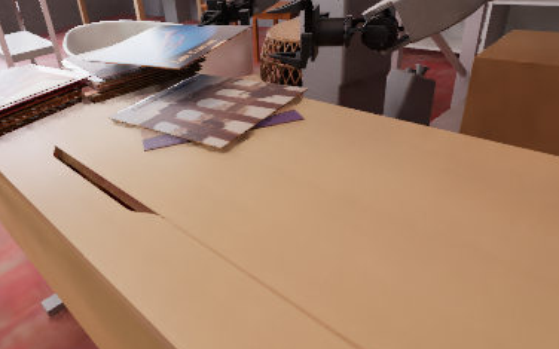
Q1. Find out if pixel (501, 223) is farther than 1000 millimeters from the camera
A) Yes
B) No
A1. B

Q2. Which has the larger distance to the camera, pixel (527, 72) or pixel (430, 268)?
A) pixel (527, 72)
B) pixel (430, 268)
A2. A

Q3. What's the depth to pixel (516, 198)?
A) 308 millimeters
B) 594 millimeters
A3. B

Q4. Tell me the distance from the viewpoint to pixel (552, 183).
A) 306 millimeters
B) 622 millimeters
C) 886 millimeters
D) 436 millimeters
A4. B

Q5. Work out how far pixel (427, 118) is from the camera's viewpoint.
A) 663 millimeters
B) 1386 millimeters
C) 2896 millimeters
D) 6054 millimeters
A5. B

Q6. what's the real distance pixel (430, 268) to pixel (516, 198)
A) 23 millimeters
B) 93 millimeters
C) 46 millimeters
D) 186 millimeters
A6. D

Q7. At what distance from the camera does pixel (219, 189) appear?
A) 2569 millimeters
B) 1601 millimeters
C) 997 millimeters
D) 621 millimeters
A7. D

Q8. Distance from pixel (219, 189) to pixel (427, 118)?
A) 947 millimeters
B) 619 millimeters
A8. A

